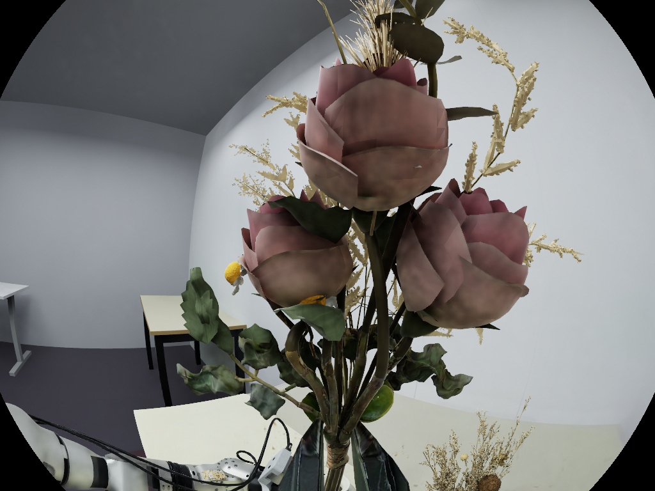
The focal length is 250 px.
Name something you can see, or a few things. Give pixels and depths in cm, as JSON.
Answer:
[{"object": "pink flower bouquet", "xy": [378, 141], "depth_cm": 4.1}]

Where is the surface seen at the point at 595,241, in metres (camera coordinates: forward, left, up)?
(0.396, -0.744, 0.012)

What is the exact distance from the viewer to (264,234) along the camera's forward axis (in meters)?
0.069

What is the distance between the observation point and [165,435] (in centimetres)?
38.6

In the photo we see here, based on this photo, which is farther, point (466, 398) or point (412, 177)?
point (466, 398)

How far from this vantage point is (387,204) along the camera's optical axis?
0.054 meters

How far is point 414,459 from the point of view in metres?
0.397

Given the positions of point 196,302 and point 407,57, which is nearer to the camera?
point 196,302

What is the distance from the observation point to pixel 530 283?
1.767ft

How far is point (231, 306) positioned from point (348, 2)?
237.4 centimetres

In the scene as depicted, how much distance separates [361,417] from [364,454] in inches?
1.37

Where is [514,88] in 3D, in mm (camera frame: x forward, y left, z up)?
(553, -642, 539)

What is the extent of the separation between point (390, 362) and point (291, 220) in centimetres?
5.9

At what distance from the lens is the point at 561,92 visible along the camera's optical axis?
0.430 meters

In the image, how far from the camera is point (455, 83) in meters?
0.712

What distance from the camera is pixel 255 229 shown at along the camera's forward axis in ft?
0.241

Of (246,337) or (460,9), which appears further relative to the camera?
(460,9)

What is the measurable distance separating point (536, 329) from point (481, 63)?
94.0 centimetres
